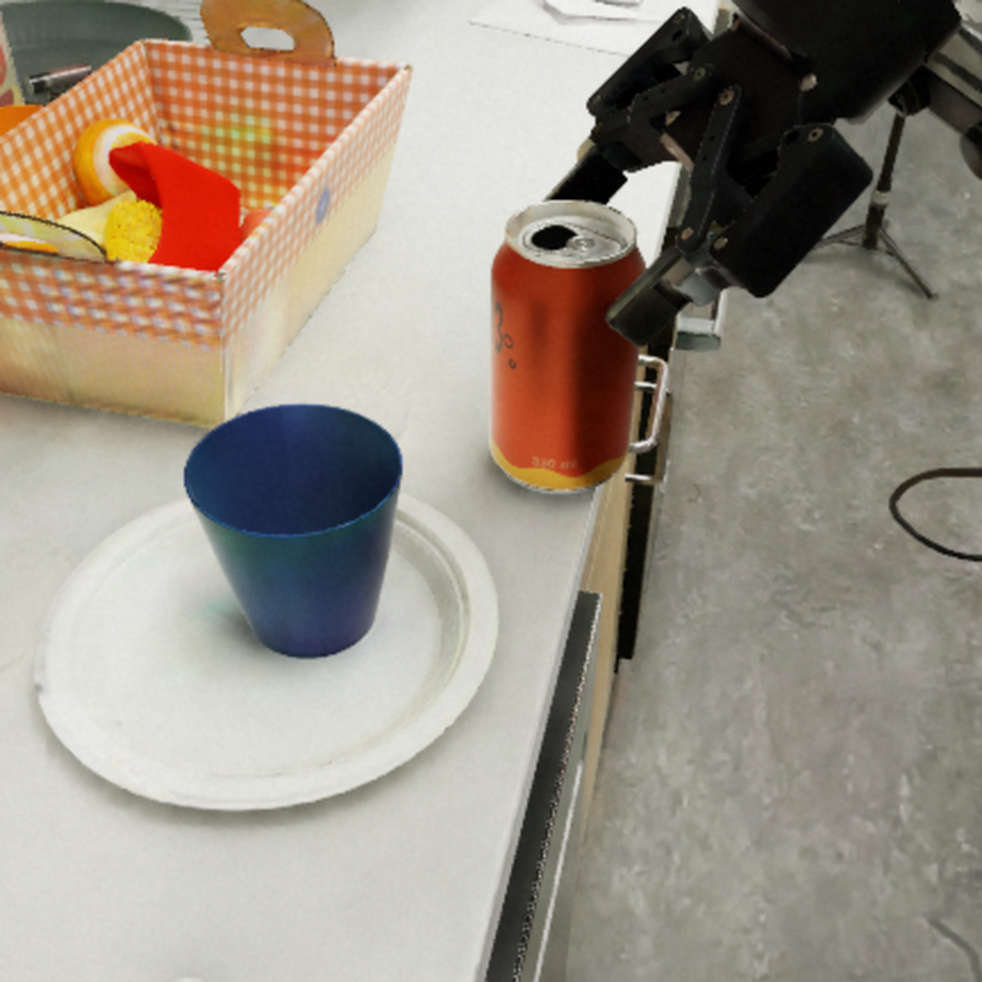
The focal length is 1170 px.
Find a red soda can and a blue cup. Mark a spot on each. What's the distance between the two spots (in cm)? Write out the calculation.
Red soda can: pixel (587, 364), depth: about 48.8 cm
Blue cup: pixel (301, 469), depth: about 47.8 cm
Difference in the image plane: about 12.6 cm
Depth difference = 48.8 - 47.8 = 1.0 cm
Distance = sqrt(difference in the image plane^2 + depth difference^2) = sqrt(12.6^2 + 1.0^2) = 12.6 cm
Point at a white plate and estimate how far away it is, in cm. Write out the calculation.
Location: (119, 626)
Edge pixels: (34, 655), (495, 650)
Size in pixels = sqrt((495 - 34)^2 + (655 - 650)^2) = 461 px
True size: about 17.6 cm
Distance = focal length * true size / size in pixels = 1170 * 17.6 / 461 = 44.7 cm
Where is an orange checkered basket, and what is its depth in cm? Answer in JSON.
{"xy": [319, 132], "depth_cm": 71.7}
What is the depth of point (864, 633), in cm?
165.0
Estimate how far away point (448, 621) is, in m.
0.474
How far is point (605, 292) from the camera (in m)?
0.470
